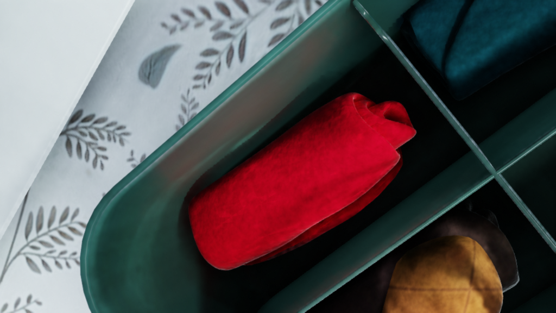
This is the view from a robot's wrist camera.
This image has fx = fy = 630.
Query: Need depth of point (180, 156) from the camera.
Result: 19.3 cm.
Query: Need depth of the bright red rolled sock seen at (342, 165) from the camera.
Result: 20.0 cm.
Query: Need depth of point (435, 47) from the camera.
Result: 20.8 cm.
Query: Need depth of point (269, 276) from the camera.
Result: 26.3 cm.
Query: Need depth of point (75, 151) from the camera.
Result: 27.8 cm.
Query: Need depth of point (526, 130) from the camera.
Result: 19.5 cm.
